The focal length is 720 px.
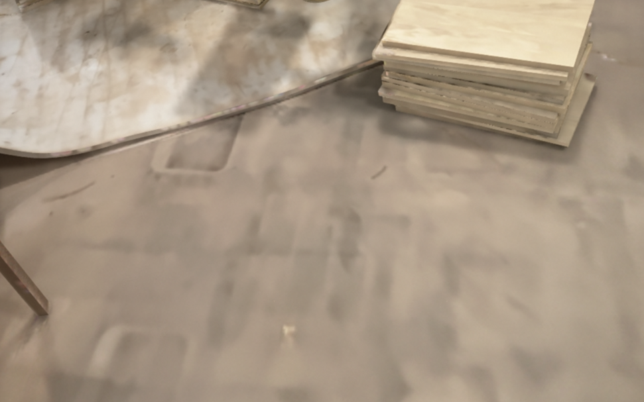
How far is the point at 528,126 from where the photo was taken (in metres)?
1.69

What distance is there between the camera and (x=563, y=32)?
1.63 m

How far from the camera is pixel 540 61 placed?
1.58m

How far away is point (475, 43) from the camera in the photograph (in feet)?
5.43

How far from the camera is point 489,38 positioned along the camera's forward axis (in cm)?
165.9

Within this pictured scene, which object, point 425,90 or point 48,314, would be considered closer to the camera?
point 48,314

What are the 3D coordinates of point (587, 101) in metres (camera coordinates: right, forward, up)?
(0.646, 1.752, 0.242)

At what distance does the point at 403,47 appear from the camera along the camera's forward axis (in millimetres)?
1707

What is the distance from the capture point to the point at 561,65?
1564mm

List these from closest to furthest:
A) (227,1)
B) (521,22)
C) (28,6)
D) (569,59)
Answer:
1. (569,59)
2. (521,22)
3. (227,1)
4. (28,6)

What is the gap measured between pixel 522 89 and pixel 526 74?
64 millimetres

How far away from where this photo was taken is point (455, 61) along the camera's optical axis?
5.428ft

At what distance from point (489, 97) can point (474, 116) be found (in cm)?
6.3

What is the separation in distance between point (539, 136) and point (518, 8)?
309mm

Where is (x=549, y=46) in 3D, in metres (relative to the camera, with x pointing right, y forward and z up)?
(0.509, 1.609, 0.347)

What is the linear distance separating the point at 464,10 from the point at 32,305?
1219 mm

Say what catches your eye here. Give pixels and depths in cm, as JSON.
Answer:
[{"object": "board", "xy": [408, 56], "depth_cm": 169.2}]
